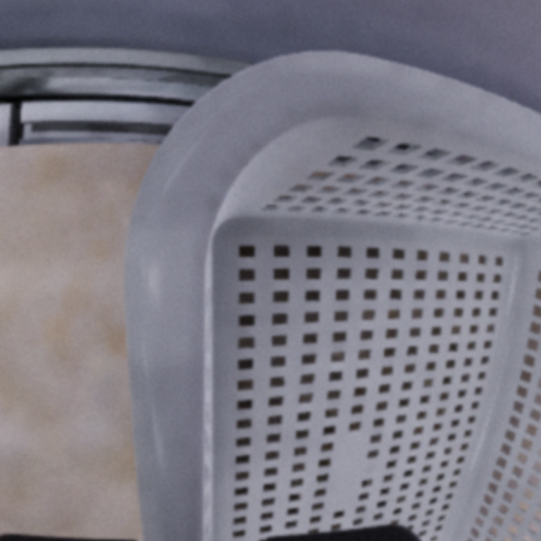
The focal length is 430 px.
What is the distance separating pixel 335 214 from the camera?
0.185 meters

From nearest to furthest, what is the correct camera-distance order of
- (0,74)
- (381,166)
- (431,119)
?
1. (431,119)
2. (381,166)
3. (0,74)

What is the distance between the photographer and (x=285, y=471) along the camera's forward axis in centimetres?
21.2

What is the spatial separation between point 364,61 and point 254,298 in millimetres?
132

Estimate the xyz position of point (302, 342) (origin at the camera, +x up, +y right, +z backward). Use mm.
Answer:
(-34, 15, -204)

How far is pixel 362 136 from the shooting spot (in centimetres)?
9.7

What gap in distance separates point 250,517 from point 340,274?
140 mm

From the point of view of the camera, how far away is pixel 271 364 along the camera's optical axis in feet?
0.671

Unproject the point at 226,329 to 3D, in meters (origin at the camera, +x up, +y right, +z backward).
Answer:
(-0.026, -0.019, -0.190)

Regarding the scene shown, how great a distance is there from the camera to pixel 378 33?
196 mm

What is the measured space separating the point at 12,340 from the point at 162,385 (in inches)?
4.94

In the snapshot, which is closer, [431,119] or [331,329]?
[431,119]

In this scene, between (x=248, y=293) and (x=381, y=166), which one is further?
(x=248, y=293)

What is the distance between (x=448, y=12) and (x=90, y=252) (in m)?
0.188

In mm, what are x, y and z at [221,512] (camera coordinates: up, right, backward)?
(-128, -23, -202)

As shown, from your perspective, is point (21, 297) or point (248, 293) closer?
point (21, 297)

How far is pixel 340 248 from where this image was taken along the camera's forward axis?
20.9 centimetres

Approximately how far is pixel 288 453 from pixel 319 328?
0.225 feet

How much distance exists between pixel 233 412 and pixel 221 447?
19mm

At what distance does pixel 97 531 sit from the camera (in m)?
0.184

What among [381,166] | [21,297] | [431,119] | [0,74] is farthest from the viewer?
[0,74]

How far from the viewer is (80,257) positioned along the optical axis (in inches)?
6.62

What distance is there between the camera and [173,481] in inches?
3.09
